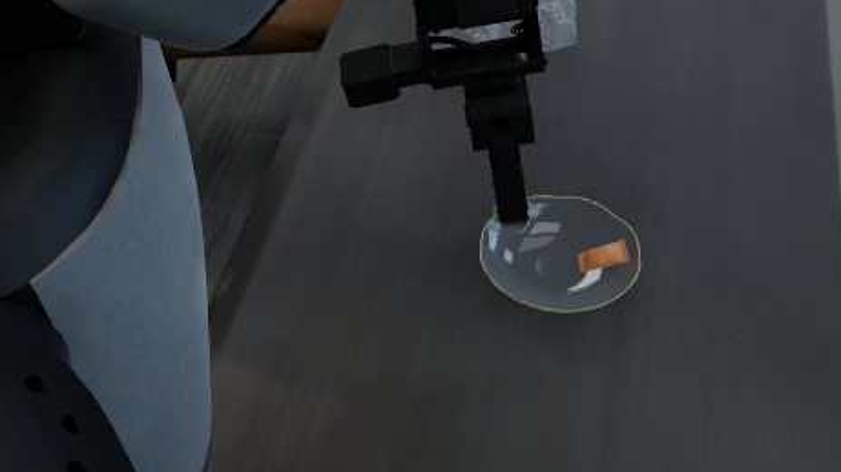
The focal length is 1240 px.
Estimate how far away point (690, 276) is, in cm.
120.8
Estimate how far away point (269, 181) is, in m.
1.352
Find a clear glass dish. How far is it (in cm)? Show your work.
Position in the image: (542, 285)
Endpoints: (479, 254), (639, 254)
Size in the image = 639 - 479 = 160 px
Real size ≈ 15.4 cm
Depth = focal length · real size / size in the image = 1240 · 15.4 / 160 = 119.3 cm
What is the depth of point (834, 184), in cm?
129.3
